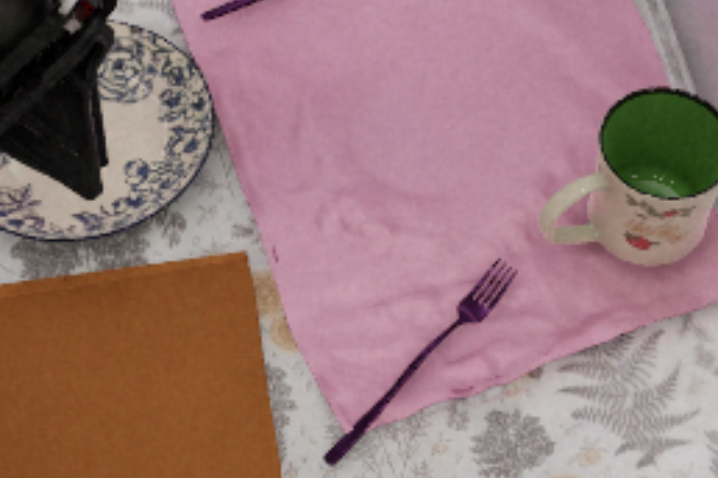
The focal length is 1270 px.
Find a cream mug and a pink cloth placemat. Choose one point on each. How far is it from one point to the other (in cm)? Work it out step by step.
Cream mug: pixel (663, 173), depth ≈ 106.4 cm
Pink cloth placemat: pixel (357, 215), depth ≈ 102.6 cm
Gap across the image ≈ 25.4 cm
Depth gap = 106.4 - 102.6 = 3.8 cm
Straight-line distance = √(gap across the image² + depth gap²) = √(25.4² + 3.8²) = 25.7 cm
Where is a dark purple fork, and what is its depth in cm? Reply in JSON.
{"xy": [471, 315], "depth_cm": 100.3}
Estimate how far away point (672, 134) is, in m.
1.019
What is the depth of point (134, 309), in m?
0.986
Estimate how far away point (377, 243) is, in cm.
102.2
